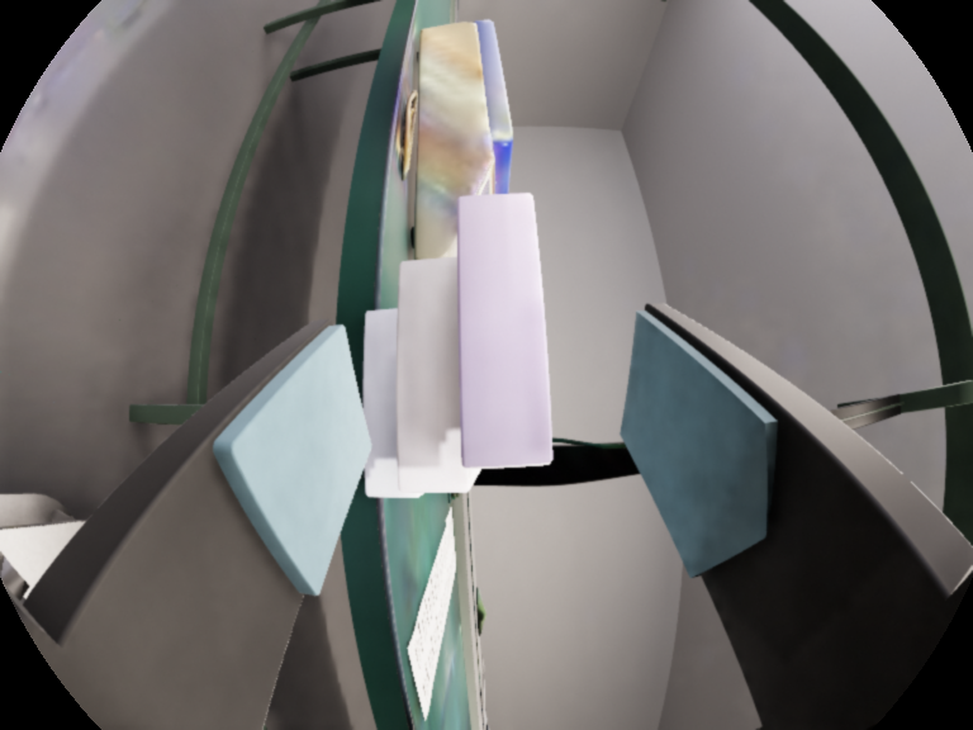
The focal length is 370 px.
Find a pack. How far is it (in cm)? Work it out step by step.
Pixel: (492, 226)
Edge pixels: (458, 332), (545, 329)
Span in the image = √((545 − 458)² + (332 − 329)²) = 87 px
True span ≈ 3.0 cm
Depth = focal length × true span ÷ span in the image = 370 × 3.0 ÷ 87 = 12.8 cm
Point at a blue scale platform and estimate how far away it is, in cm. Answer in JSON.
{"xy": [501, 128], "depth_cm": 31.3}
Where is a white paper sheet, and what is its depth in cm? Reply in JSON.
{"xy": [419, 646], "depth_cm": 23.5}
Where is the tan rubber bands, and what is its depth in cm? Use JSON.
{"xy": [407, 146], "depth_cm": 27.7}
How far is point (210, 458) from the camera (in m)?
0.030
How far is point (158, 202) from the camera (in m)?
0.588
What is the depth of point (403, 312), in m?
0.159
